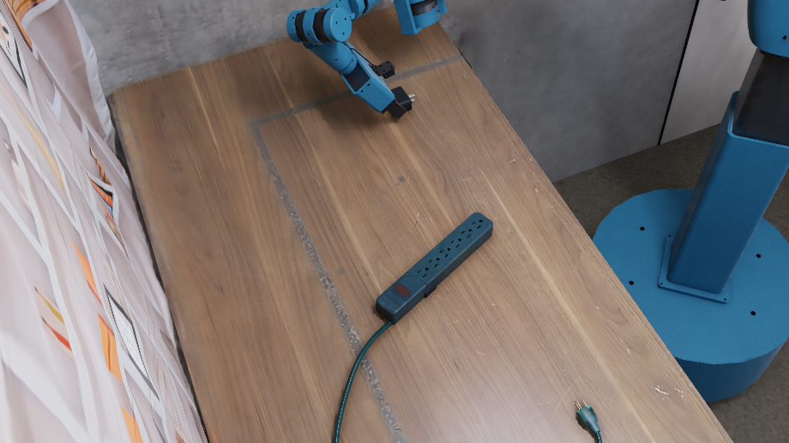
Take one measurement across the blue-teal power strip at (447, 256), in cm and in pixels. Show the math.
Physical span ~ 26.8 cm
Edges: (380, 316), (489, 220)
Span in pixels = sqrt((489 - 380)**2 + (316 - 220)**2) = 145 px
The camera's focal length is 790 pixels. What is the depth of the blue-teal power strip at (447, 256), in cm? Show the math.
Depth = focal length * physical span / span in pixels = 790 * 26.8 / 145 = 146.0 cm
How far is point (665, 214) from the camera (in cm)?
221.0
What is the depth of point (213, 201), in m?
1.520
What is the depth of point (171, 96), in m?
1.695
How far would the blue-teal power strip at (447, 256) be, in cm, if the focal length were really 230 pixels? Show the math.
Depth = focal length * physical span / span in pixels = 230 * 26.8 / 145 = 42.5 cm
